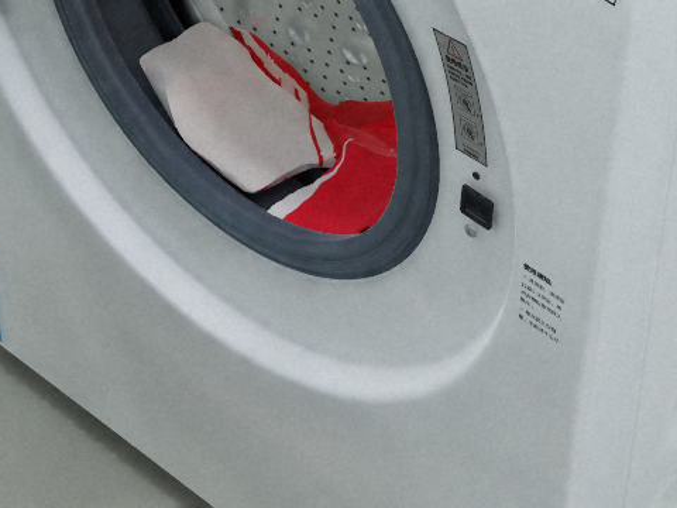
Seen from the camera, point (x=222, y=352) lies at a depth of one hundred eighty-one centimetres.
Of point (x=430, y=148) and point (x=147, y=2), the shallower in depth is point (x=430, y=148).
Point (x=123, y=347) sits deeper in the scene than point (x=576, y=287), by forty-two centimetres.
The distance from point (x=576, y=287) to point (x=123, y=347) is fifty-one centimetres.
From the lens, point (x=153, y=75) is about one hundred seventy-eight centimetres away.
